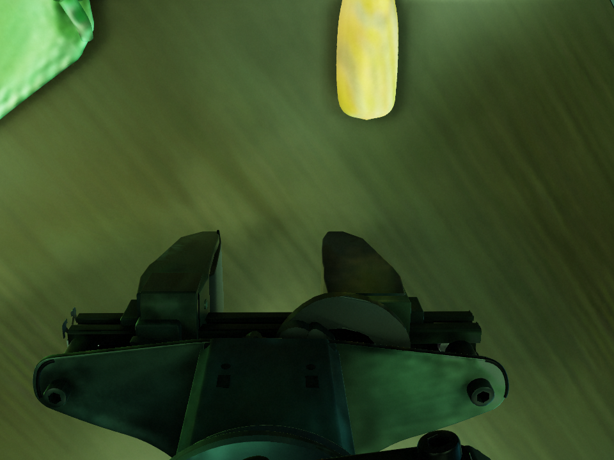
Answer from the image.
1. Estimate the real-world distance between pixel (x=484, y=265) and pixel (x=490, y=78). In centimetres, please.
6.8 centimetres
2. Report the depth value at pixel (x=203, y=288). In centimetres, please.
16.0 centimetres
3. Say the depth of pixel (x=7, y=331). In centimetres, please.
22.8 centimetres
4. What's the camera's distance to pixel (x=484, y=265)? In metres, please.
0.254 metres
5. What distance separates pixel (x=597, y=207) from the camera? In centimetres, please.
25.7 centimetres
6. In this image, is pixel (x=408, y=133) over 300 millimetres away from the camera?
no
